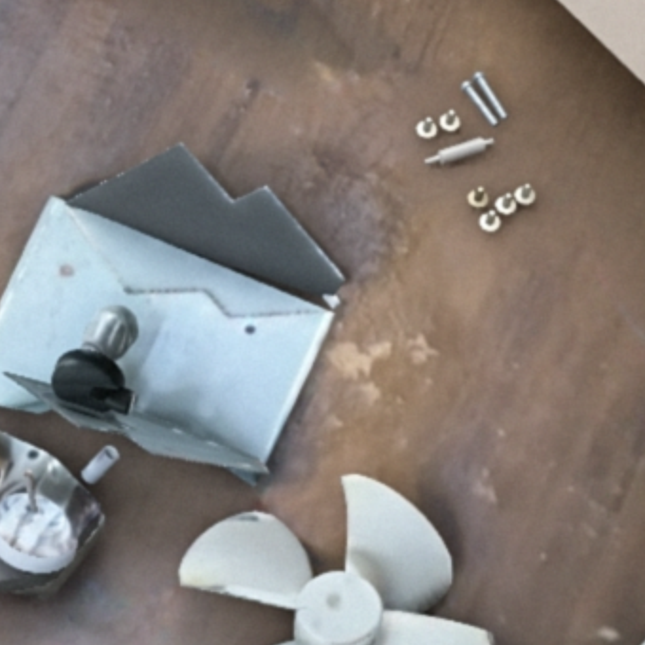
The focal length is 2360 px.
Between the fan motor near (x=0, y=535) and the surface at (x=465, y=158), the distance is 279mm.
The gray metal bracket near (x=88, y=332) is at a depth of 930mm.
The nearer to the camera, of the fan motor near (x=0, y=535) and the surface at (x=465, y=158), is the fan motor near (x=0, y=535).
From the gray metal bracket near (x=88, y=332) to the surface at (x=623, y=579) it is 232mm.
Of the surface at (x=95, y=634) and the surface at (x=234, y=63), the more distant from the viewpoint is the surface at (x=234, y=63).
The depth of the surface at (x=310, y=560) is 922mm.
